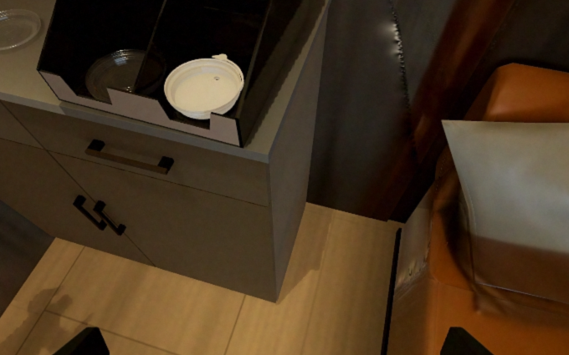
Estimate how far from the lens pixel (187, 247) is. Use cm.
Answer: Approximately 83.0 centimetres
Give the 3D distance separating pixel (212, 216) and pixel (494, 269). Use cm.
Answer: Approximately 52.8 centimetres
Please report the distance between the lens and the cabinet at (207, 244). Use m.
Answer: Approximately 0.764 metres
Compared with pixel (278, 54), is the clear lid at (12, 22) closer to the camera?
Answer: Nope
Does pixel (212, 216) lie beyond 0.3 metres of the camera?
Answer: Yep
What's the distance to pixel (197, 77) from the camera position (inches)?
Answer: Approximately 17.8 inches
